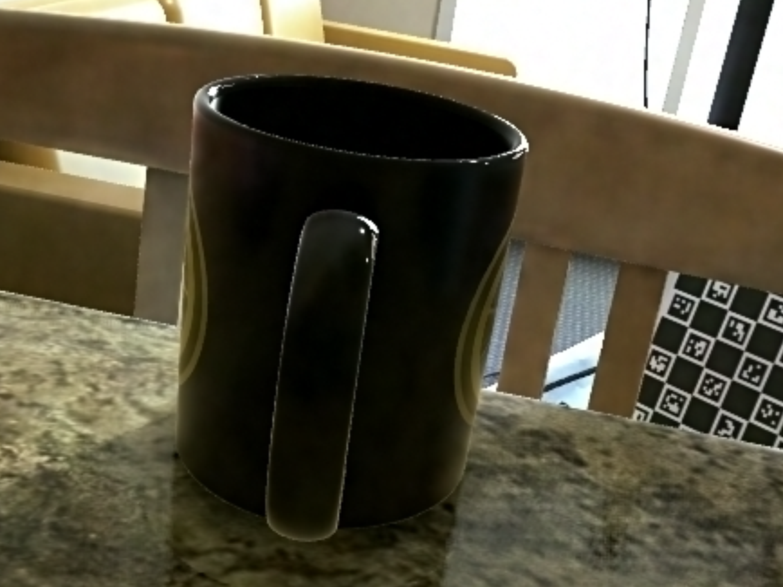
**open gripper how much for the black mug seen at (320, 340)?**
around 7.8 cm

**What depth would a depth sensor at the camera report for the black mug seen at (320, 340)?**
around 19.5 cm

